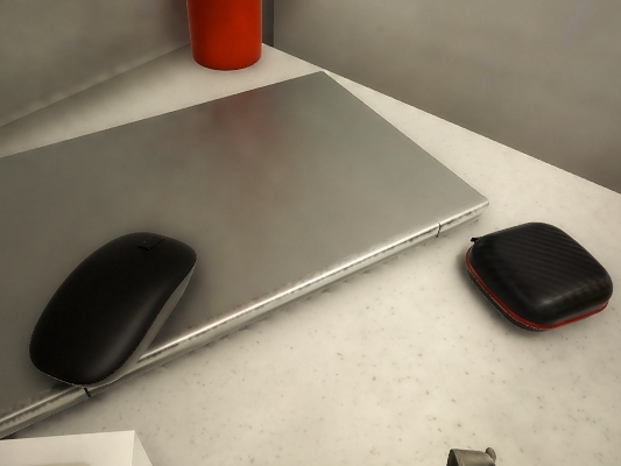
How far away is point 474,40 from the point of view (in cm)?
49.9

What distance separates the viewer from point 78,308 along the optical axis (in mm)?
246

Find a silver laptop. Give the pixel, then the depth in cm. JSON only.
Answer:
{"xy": [231, 190], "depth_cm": 36.5}

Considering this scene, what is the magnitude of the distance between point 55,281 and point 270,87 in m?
0.28

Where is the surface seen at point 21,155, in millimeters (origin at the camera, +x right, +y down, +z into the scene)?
(-235, -63, 377)

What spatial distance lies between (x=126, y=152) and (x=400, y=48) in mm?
329

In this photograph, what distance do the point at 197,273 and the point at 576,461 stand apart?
0.773 feet

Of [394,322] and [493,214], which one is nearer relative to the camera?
[394,322]

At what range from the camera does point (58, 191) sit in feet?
1.15

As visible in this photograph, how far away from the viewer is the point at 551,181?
0.43 m

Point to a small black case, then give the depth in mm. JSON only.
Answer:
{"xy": [547, 281], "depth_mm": 309}

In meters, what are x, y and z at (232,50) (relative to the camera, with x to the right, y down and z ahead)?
(-0.084, -0.195, 0.515)

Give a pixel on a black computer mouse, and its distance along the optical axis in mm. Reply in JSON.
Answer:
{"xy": [120, 313], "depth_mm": 246}

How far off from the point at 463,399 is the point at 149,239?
20.9 centimetres

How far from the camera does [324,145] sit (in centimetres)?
41.3

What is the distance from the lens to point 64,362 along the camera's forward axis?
0.23 metres

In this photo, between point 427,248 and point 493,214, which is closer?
point 427,248

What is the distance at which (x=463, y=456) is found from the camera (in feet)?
0.26

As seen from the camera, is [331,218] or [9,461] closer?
[9,461]

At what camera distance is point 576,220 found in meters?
0.40
